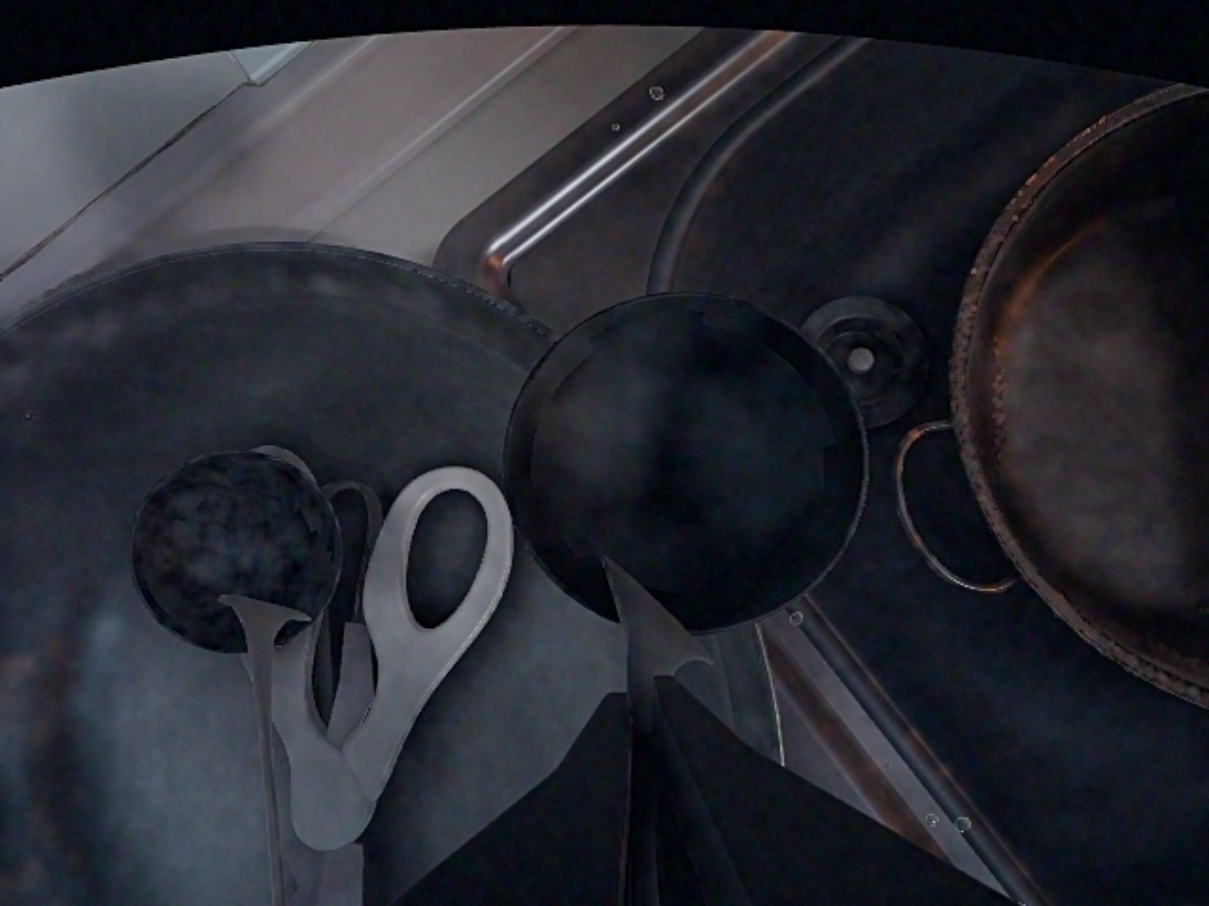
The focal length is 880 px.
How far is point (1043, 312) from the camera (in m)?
0.477
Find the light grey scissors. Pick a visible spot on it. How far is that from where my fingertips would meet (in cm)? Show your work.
Where the fingertips would meet: at (639, 721), depth ≈ 12.6 cm
Light grey scissors: at (335, 778), depth ≈ 27.5 cm
Forward = object depth − fingertip depth = 27.5 − 12.6 = 14.9 cm
Right of the fingertips ≈ -8.9 cm
Down from the fingertips ≈ 6.3 cm
Total distance = √(forward² + right² + down²) = √(14.9² + (-8.9)² + 6.3²) = 18.5 cm
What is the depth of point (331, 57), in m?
0.280
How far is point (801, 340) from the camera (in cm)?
17.3
